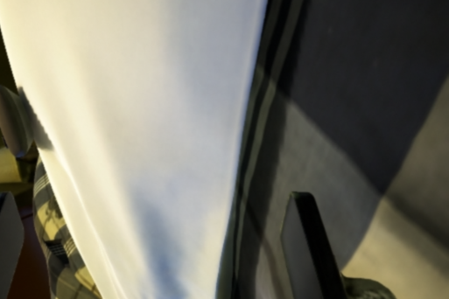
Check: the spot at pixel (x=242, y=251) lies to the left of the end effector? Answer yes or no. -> No
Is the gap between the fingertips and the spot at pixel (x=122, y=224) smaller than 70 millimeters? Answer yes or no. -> No
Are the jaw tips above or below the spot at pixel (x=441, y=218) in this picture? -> Above
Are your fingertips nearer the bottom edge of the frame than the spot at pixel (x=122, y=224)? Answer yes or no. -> No
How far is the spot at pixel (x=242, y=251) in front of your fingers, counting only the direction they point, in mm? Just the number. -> 52
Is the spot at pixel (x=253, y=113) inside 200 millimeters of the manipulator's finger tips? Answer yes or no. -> Yes
